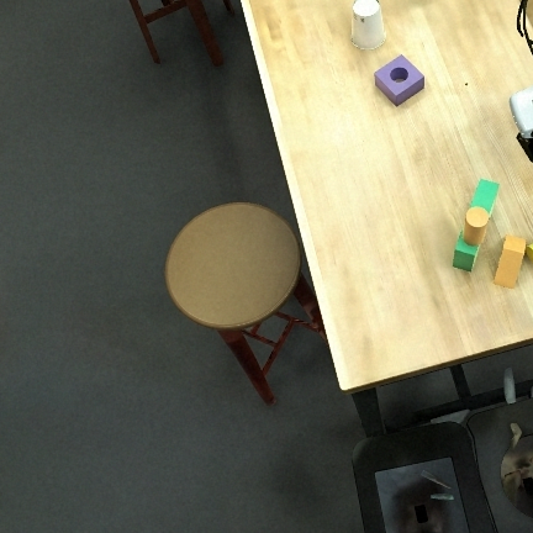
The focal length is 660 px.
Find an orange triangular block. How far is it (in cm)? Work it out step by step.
Location: (511, 273)
Edge pixels: (503, 287), (517, 237)
Apparent size = sqrt((517 - 503)^2 + (287 - 237)^2) = 52 px
Actual size: about 9.9 cm
Distance = focal length * actual size / apparent size = 660 * 9.9 / 52 = 125.7 cm
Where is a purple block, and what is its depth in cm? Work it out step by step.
Location: (411, 84)
Edge pixels: (381, 92), (416, 68)
Apparent size = sqrt((416 - 381)^2 + (92 - 68)^2) = 42 px
Actual size: about 8.6 cm
Distance = focal length * actual size / apparent size = 660 * 8.6 / 42 = 135.1 cm
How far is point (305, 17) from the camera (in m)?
1.485
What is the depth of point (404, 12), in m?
1.466
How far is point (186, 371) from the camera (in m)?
2.214
